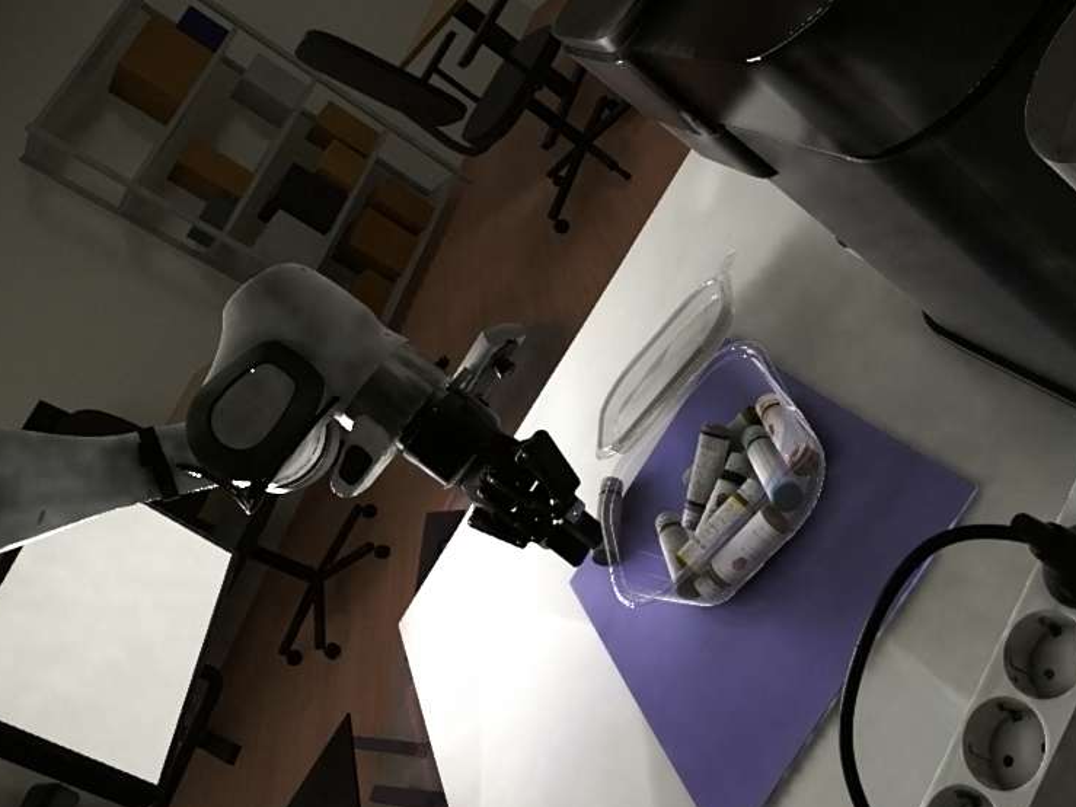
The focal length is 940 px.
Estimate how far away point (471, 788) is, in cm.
81.0
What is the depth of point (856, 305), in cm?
70.2
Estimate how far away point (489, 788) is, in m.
0.786
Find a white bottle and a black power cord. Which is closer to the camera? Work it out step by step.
White bottle: at (720, 442), depth ≈ 68.7 cm
Black power cord: at (851, 688), depth ≈ 40.7 cm
Depths: 40.7 < 68.7
Answer: black power cord
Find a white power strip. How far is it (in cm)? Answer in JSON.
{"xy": [1073, 726], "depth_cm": 38.4}
